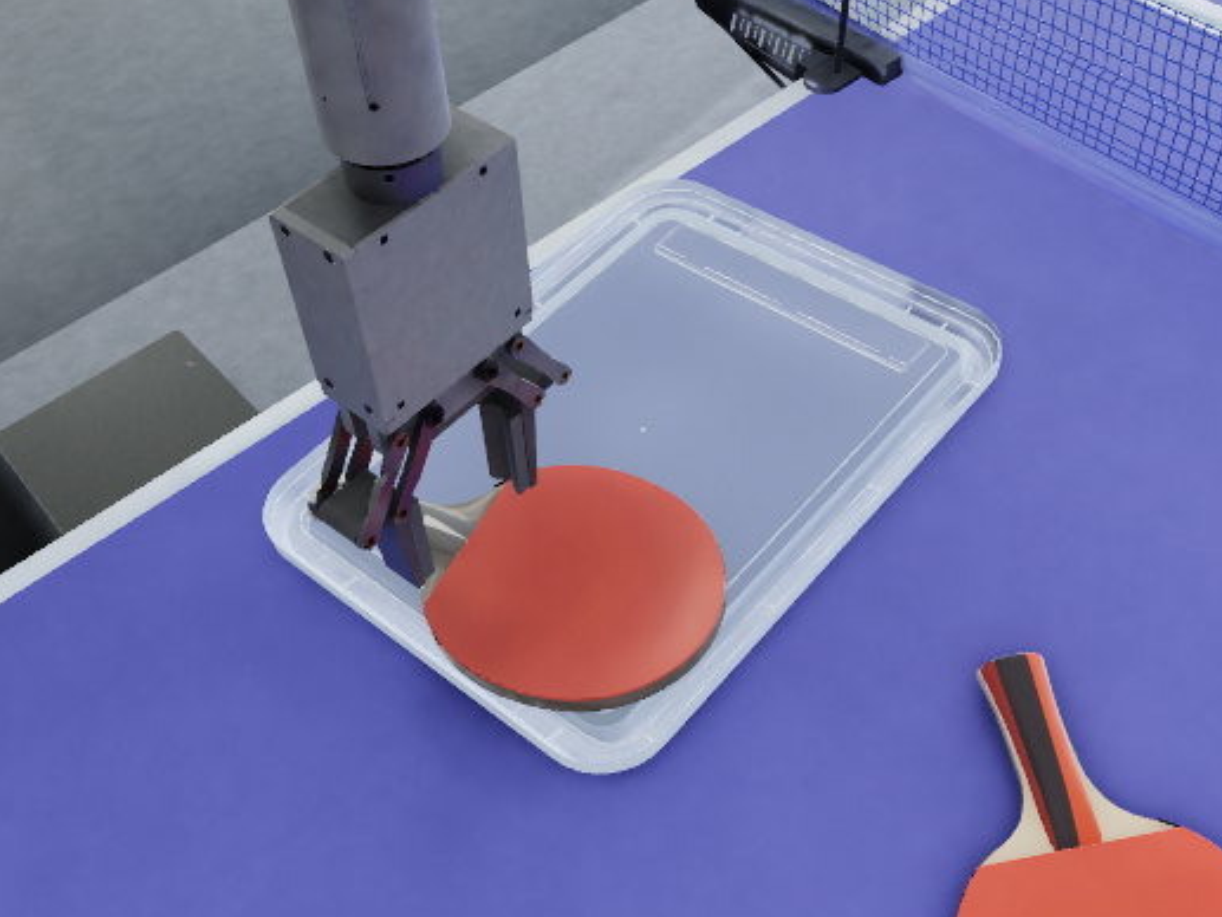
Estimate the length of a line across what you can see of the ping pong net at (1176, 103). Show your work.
Actual span ≈ 14.6 cm
Endpoints: (1134, 207), (1218, 5)
Apparent span = √((1218 - 1134)² + (207 - 5)²) = 219 px
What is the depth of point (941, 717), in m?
0.678
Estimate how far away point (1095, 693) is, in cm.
67.9
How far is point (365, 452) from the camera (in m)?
0.583
